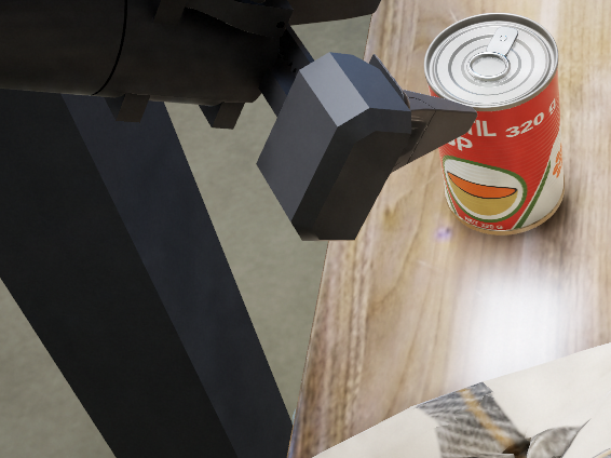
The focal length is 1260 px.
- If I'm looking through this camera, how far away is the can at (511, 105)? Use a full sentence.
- The distance from the camera to the can at (511, 105) is 23.9 in.
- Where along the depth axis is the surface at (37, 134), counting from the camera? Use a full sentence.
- In camera coordinates, the surface at (37, 134) has a depth of 37.3 in.
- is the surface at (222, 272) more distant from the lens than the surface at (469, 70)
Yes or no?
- Yes.
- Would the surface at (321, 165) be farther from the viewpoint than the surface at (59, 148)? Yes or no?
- No.
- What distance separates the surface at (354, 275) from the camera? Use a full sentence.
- From the lens, the surface at (354, 275) is about 27.1 in away.
